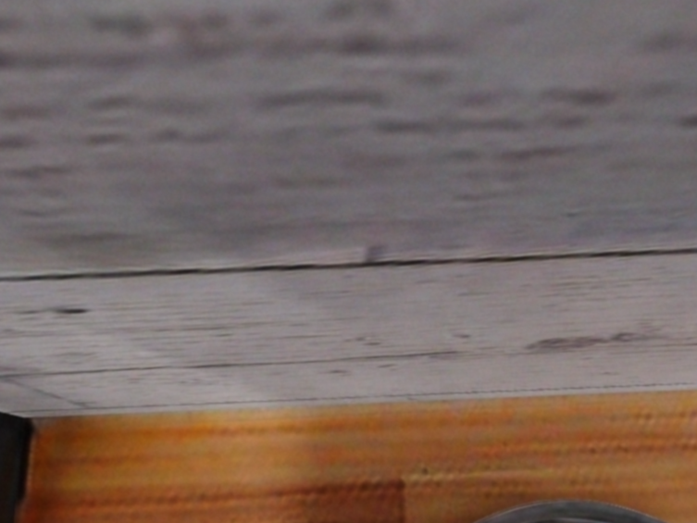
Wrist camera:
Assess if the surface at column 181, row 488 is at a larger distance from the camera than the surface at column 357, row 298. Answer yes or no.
yes
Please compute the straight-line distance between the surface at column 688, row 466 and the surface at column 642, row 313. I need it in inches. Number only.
4.3
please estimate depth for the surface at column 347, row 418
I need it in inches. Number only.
7.1
